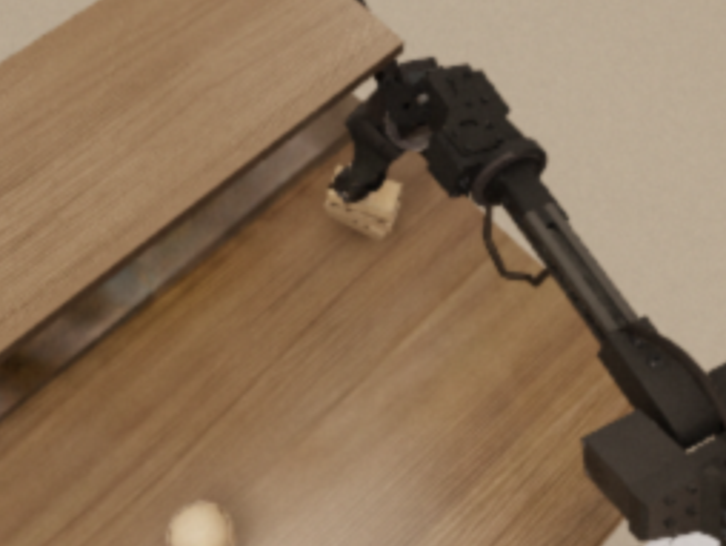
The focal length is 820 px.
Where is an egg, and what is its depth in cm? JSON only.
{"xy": [210, 530], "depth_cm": 58.4}
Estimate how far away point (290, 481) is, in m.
0.68
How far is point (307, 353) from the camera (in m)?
0.72
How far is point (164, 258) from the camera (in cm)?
74.2
